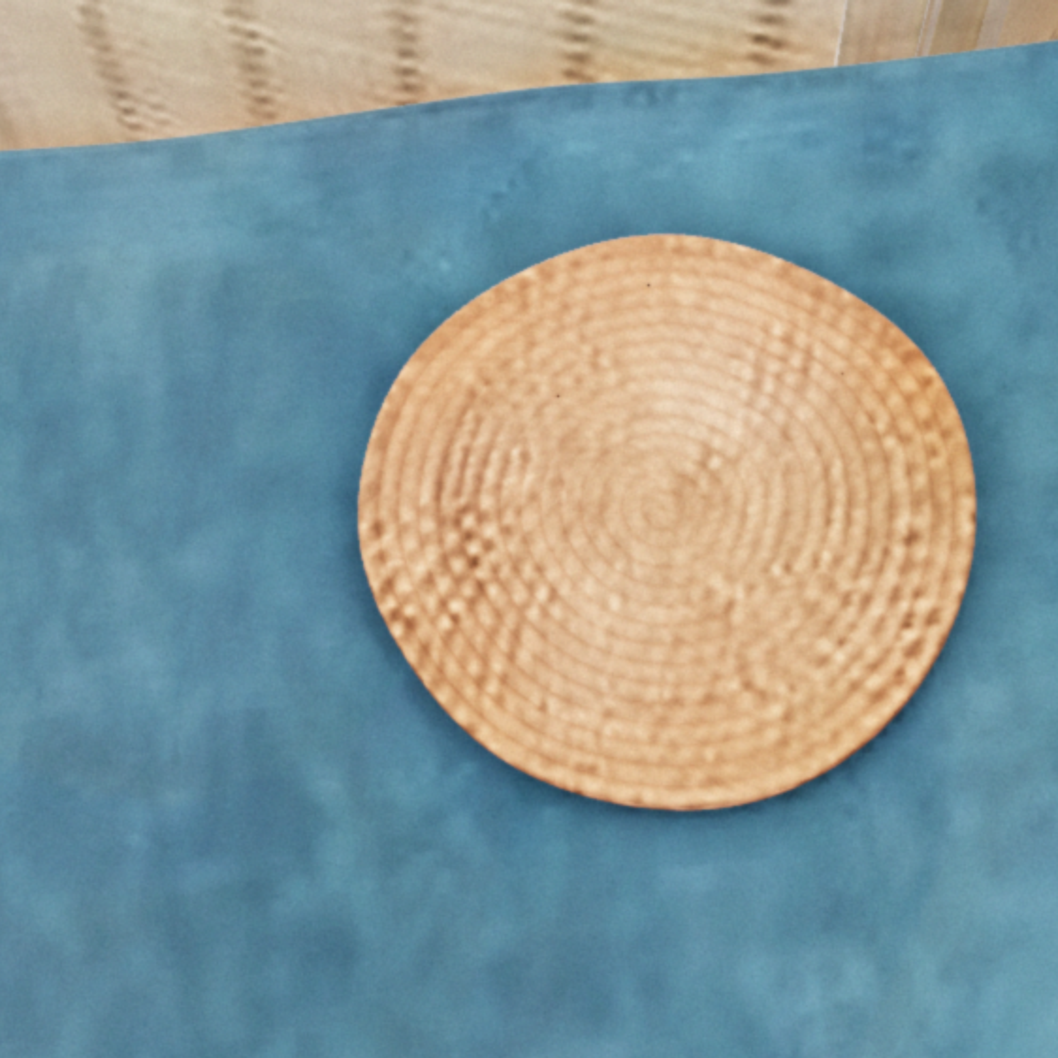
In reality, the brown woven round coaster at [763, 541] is 151 mm wide.
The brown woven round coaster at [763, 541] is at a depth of 501 mm.
